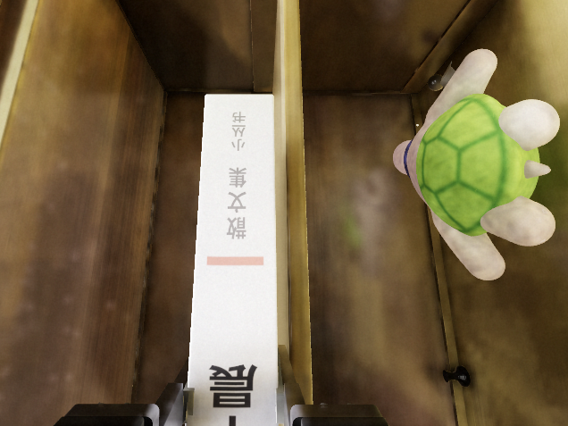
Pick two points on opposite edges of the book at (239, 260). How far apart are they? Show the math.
Actual size ≈ 3.6 cm
Opposite edges: (194, 260), (275, 260)
Size in the image = 275 - 194 = 81 px
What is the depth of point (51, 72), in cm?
28.9
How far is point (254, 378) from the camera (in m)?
0.13
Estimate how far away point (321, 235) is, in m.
0.55
